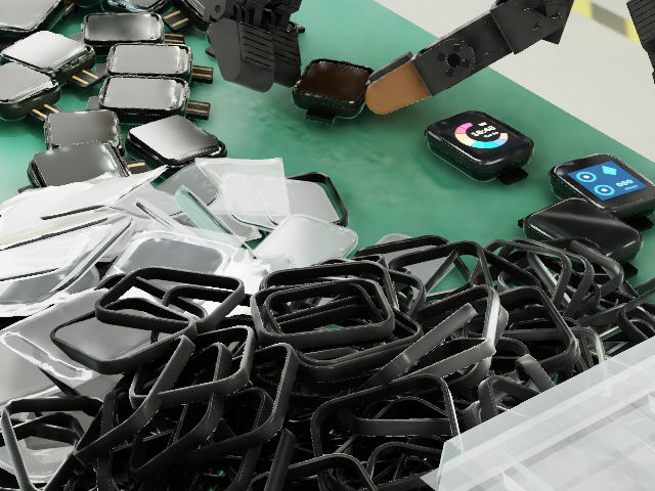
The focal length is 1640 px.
Question: depth of the point at (570, 37)
In m, please. No need to be exact.
Answer: 2.59 m

Question: depth of the point at (489, 363)
In m, please. No need to be exact.
Answer: 0.52 m

Question: depth of the point at (219, 357)
In m, please. No need to be exact.
Answer: 0.50 m

Question: depth of the point at (500, 204)
In m, please. No need to be exact.
Answer: 0.73 m

Question: depth of the point at (179, 344)
In m, please. No need to be exact.
Answer: 0.50 m

